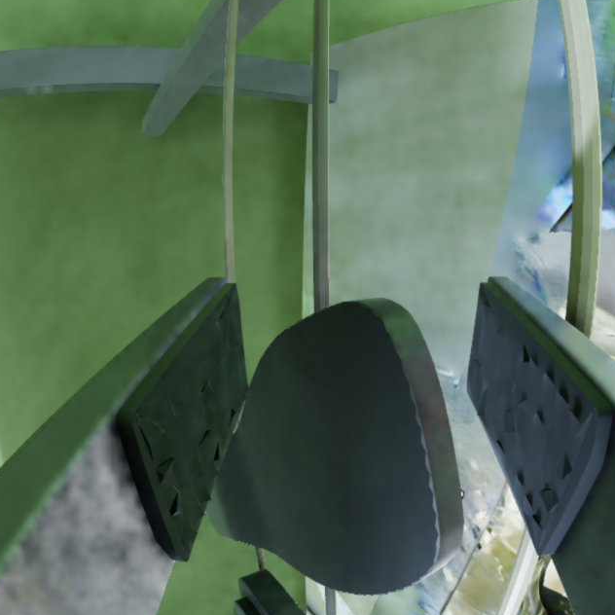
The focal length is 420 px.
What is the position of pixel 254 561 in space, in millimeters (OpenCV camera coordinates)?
(-147, 640, 916)

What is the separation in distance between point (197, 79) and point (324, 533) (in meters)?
0.360

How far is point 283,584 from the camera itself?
0.976m

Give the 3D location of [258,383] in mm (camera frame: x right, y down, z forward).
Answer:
(-19, 29, 157)

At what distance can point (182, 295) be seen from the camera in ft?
2.433

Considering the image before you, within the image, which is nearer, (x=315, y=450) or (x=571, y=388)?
(x=571, y=388)

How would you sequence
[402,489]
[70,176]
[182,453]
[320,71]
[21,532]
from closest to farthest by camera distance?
[21,532]
[182,453]
[402,489]
[320,71]
[70,176]

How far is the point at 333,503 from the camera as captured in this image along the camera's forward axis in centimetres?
11.6

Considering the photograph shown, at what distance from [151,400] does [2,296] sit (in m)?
0.736

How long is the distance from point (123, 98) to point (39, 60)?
0.317m

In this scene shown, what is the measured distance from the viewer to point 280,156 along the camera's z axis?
0.786 meters

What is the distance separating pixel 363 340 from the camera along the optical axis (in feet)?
0.304

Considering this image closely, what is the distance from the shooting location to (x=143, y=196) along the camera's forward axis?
675 millimetres

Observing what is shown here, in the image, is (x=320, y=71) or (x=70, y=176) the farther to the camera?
(x=70, y=176)

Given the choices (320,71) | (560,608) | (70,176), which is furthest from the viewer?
(70,176)

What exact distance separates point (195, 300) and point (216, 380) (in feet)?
0.044

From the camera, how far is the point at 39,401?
63.3 cm

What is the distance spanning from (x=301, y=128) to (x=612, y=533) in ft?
2.818

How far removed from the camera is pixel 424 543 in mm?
80

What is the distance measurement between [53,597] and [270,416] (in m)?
0.129

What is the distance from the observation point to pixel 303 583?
101.0 cm

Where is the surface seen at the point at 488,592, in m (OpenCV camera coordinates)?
(0.186, 0.304, 0.340)

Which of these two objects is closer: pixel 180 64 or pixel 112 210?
pixel 180 64
